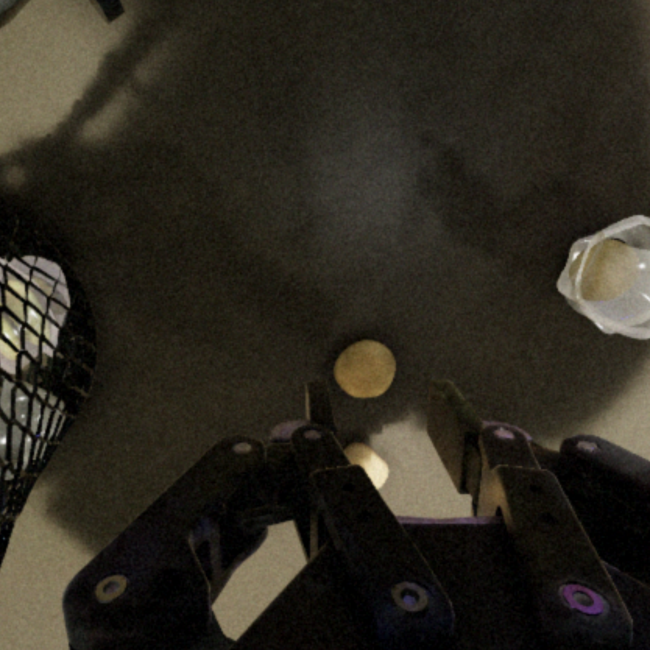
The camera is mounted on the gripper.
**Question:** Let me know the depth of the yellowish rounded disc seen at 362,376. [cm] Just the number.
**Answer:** 18.8

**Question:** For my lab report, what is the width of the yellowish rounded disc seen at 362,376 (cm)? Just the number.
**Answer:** 2.5

